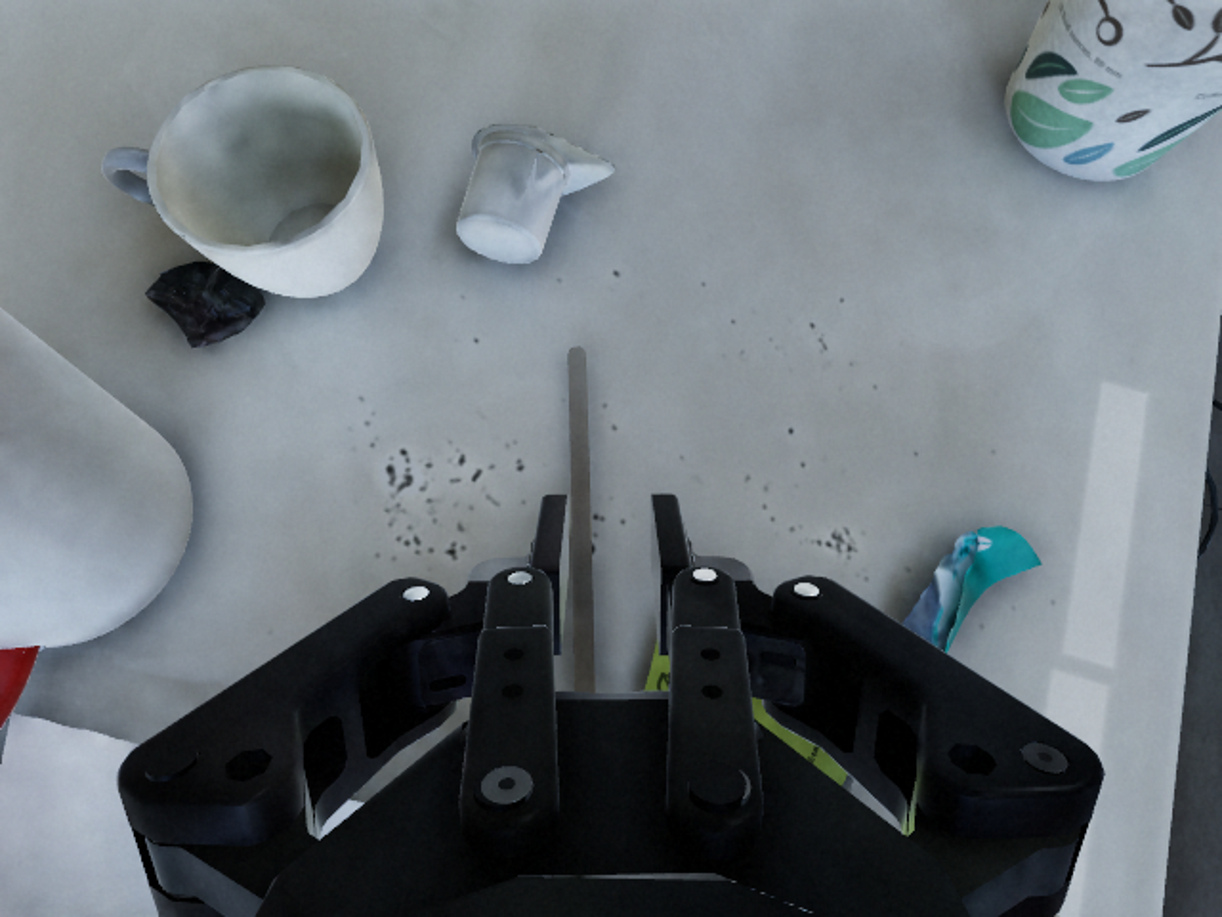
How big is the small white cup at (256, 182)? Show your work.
Physical size ~ 6.4 cm
Endpoints: (202, 253), (335, 82)
Apparent size = sqrt((335 - 202)**2 + (253 - 82)**2) = 217 px
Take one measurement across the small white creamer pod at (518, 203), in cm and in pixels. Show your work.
Physical size ~ 4.5 cm
Endpoints: (491, 259), (553, 134)
Apparent size = sqrt((553 - 491)**2 + (259 - 134)**2) = 140 px
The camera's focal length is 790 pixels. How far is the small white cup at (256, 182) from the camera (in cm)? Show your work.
Depth = focal length * physical size / apparent size = 790 * 6.4 / 217 = 23.3 cm
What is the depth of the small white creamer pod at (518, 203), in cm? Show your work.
Depth = focal length * physical size / apparent size = 790 * 4.5 / 140 = 25.4 cm
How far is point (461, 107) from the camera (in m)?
0.289
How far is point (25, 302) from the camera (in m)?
0.265
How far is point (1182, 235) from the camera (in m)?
0.274
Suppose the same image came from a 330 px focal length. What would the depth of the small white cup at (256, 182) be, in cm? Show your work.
Depth = focal length * physical size / apparent size = 330 * 6.4 / 217 = 9.7 cm
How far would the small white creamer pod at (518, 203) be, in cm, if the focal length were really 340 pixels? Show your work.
Depth = focal length * physical size / apparent size = 340 * 4.5 / 140 = 10.9 cm
